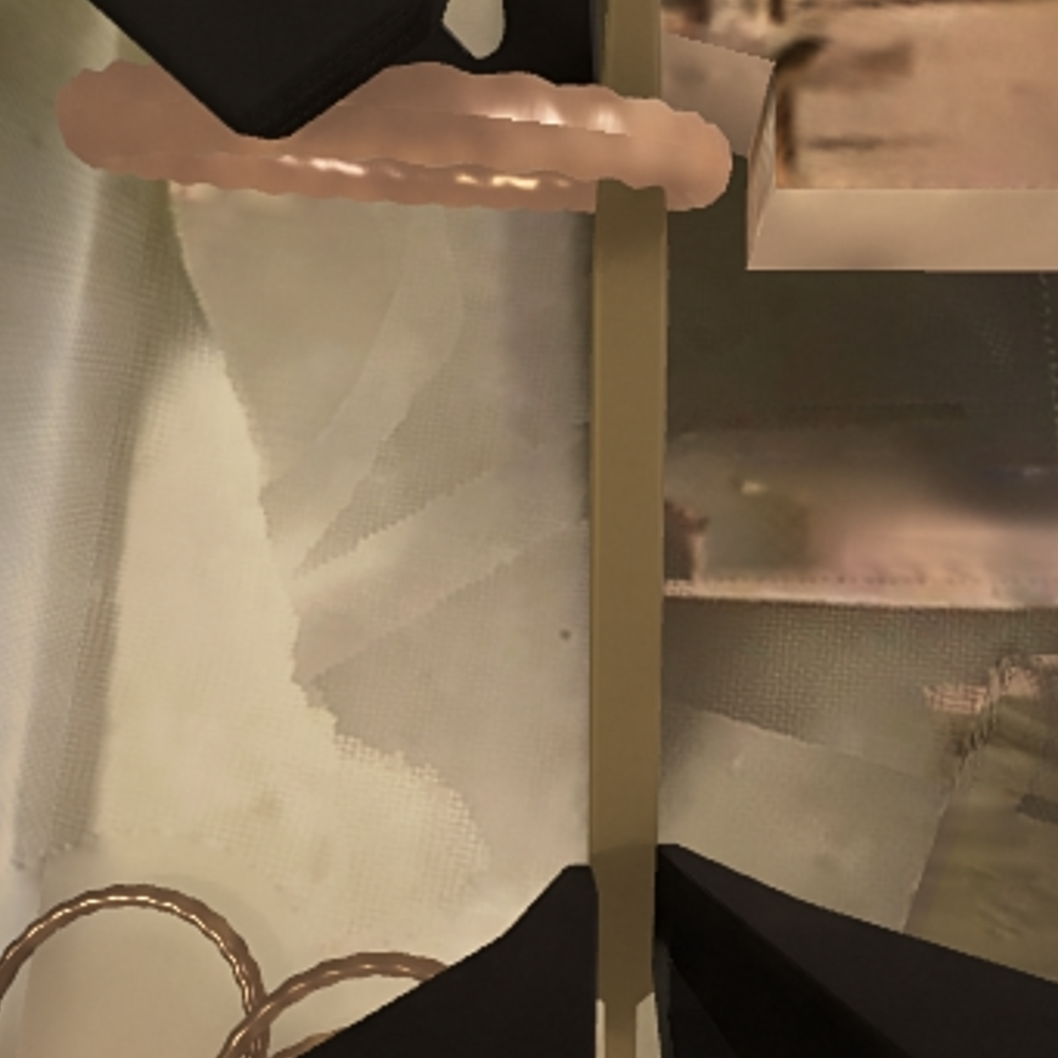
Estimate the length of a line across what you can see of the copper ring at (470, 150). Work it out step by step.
True span ≈ 4.7 cm
Edge pixels: (56, 109), (728, 154)
Span in the image = √((728 - 56)² + (154 - 109)²) = 674 px
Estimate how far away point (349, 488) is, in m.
0.181
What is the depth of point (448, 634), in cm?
17.4
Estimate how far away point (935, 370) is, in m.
0.186
